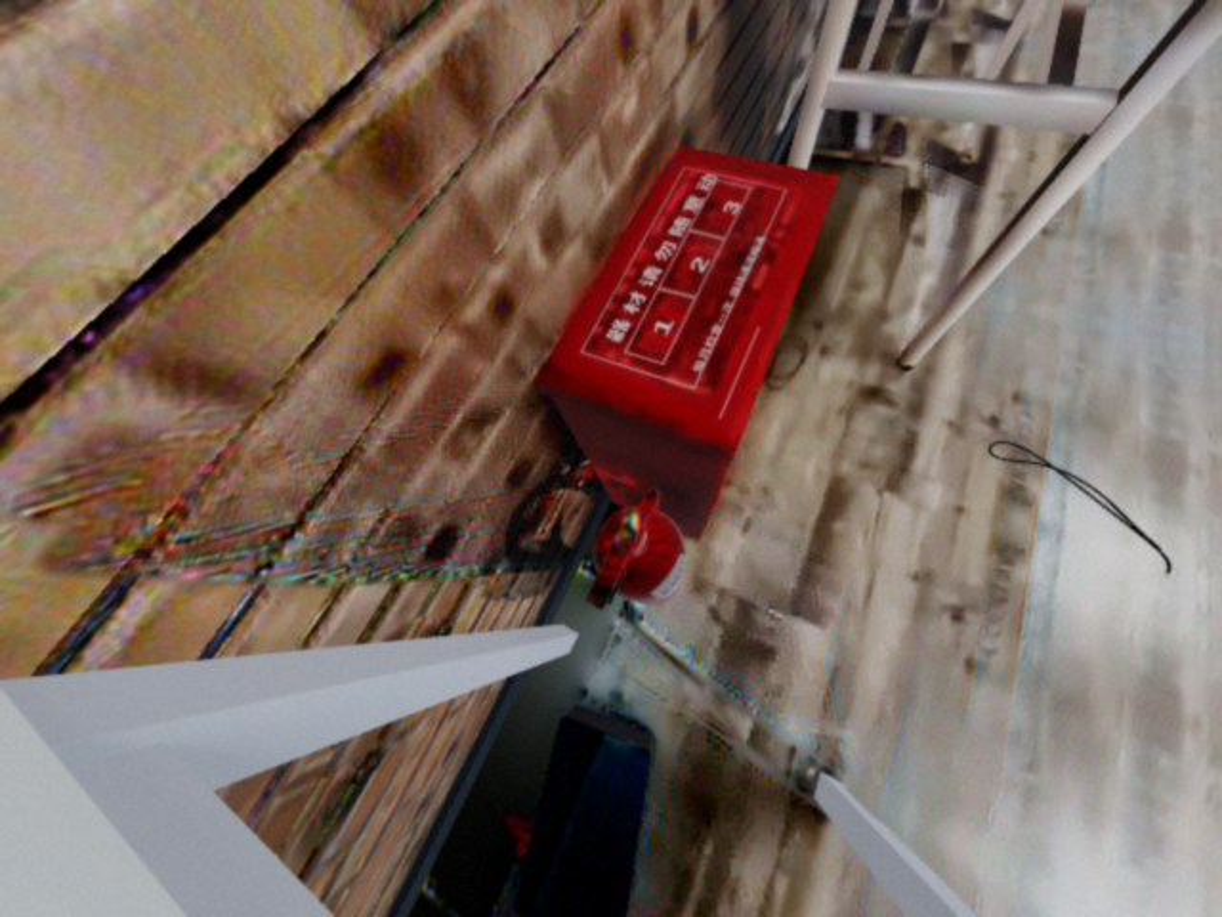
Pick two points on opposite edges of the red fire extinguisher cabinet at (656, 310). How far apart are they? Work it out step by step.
Real span ~ 20.3 cm
Edge pixels: (594, 283), (771, 359)
Span in pixels = sqrt((771 - 594)**2 + (359 - 283)**2) = 193 px
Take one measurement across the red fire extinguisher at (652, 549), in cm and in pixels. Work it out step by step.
Real span ~ 11.6 cm
Edge pixels: (594, 549), (685, 549)
Span in pixels = 685 - 594 = 91 px
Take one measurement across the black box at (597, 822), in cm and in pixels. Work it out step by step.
Real span ~ 16.2 cm
Edge pixels: (536, 807), (639, 833)
Span in pixels = sqrt((639 - 536)**2 + (833 - 807)**2) = 106 px
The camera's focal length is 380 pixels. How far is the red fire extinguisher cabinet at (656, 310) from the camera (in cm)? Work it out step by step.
Depth = focal length * real span / span in pixels = 380 * 20.3 / 193 = 40.0 cm
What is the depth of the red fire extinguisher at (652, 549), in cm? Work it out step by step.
Depth = focal length * real span / span in pixels = 380 * 11.6 / 91 = 48.4 cm
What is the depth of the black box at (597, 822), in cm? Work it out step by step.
Depth = focal length * real span / span in pixels = 380 * 16.2 / 106 = 58.1 cm
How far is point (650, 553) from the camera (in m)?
0.455
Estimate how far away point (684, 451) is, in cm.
39.2
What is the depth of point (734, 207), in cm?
42.6
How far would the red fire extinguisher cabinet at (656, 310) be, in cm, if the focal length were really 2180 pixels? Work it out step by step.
Depth = focal length * real span / span in pixels = 2180 * 20.3 / 193 = 229.3 cm
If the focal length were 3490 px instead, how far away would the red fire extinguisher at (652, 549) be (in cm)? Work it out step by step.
Depth = focal length * real span / span in pixels = 3490 * 11.6 / 91 = 444.9 cm
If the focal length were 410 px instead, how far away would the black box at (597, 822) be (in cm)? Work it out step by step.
Depth = focal length * real span / span in pixels = 410 * 16.2 / 106 = 62.7 cm
